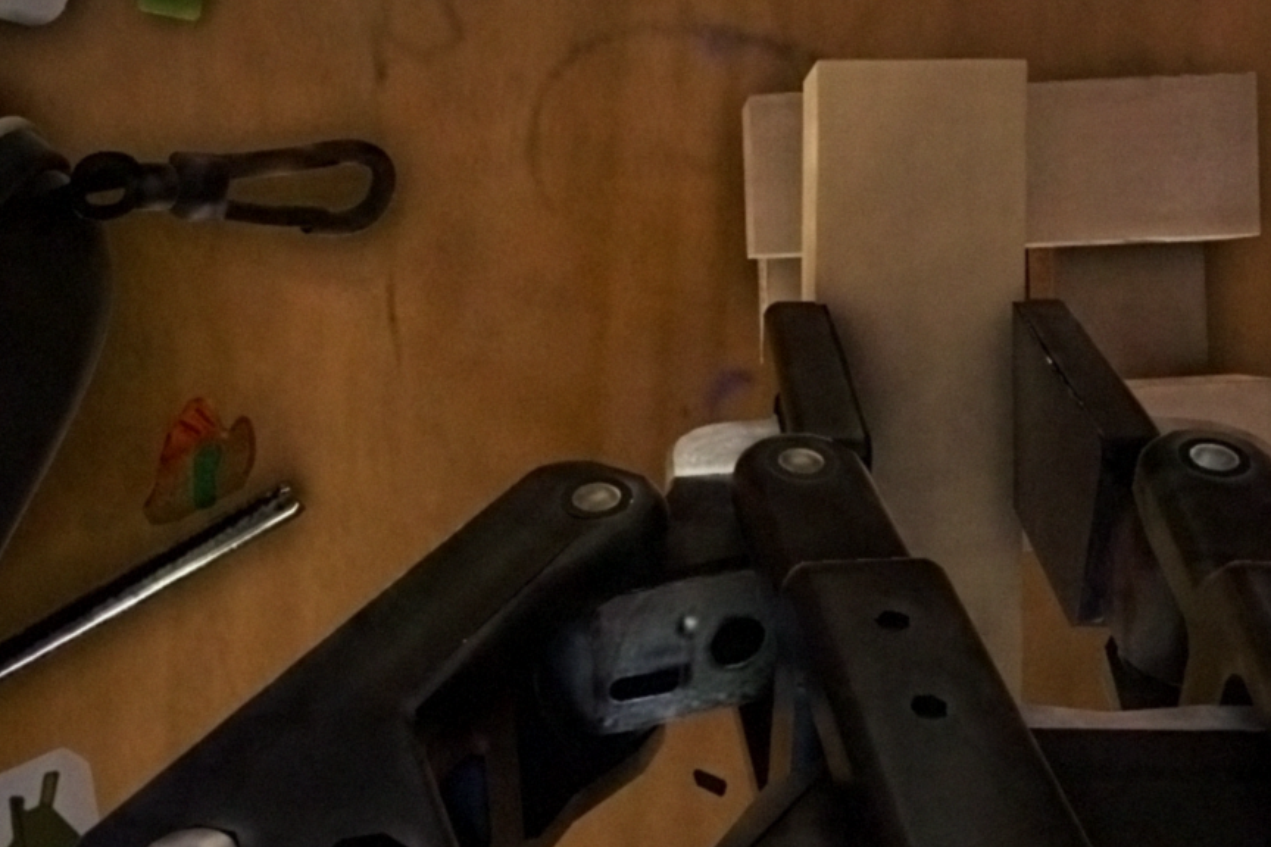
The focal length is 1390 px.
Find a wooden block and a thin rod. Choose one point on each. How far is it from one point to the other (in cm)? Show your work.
Wooden block: at (1205, 163), depth ~ 20.8 cm
Thin rod: at (197, 552), depth ~ 23.7 cm
Gap across the image ~ 17.1 cm
Depth gap = 23.7 - 20.8 = 2.9 cm
Straight-line distance = sqrt(gap across the image**2 + depth gap**2) = sqrt(17.1**2 + 2.9**2) = 17.3 cm
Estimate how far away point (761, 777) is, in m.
0.119
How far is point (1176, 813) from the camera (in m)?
0.087
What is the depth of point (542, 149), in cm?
24.0
